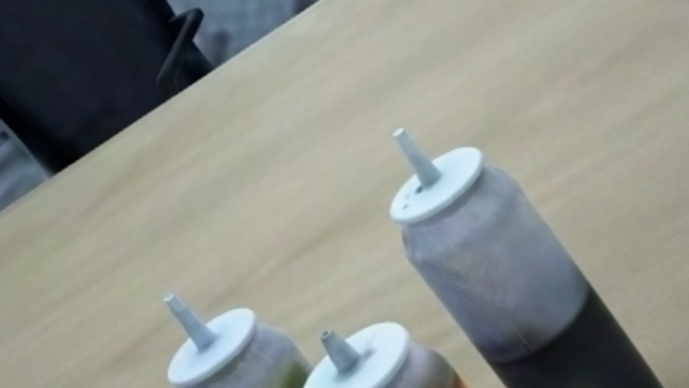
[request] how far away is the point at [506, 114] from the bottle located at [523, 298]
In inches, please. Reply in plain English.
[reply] The Euclidean distance from the bottle located at [523, 298] to the point at [506, 114] measures 18.0 inches.
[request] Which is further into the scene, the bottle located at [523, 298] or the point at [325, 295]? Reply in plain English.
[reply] Given the bottle located at [523, 298] and the point at [325, 295], the farther one from the lens is the point at [325, 295].
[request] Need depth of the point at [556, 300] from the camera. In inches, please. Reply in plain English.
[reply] The camera sees the point at [556, 300] at a depth of 20.2 inches.
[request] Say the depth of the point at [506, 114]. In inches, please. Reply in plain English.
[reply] Looking through the camera, the point at [506, 114] is about 37.6 inches away.
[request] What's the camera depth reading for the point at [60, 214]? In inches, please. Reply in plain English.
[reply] The distance from the camera to the point at [60, 214] is 57.9 inches.
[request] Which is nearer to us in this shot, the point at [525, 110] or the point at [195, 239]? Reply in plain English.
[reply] Looking at the point at [525, 110] and the point at [195, 239], the camera sits closer to the point at [525, 110].
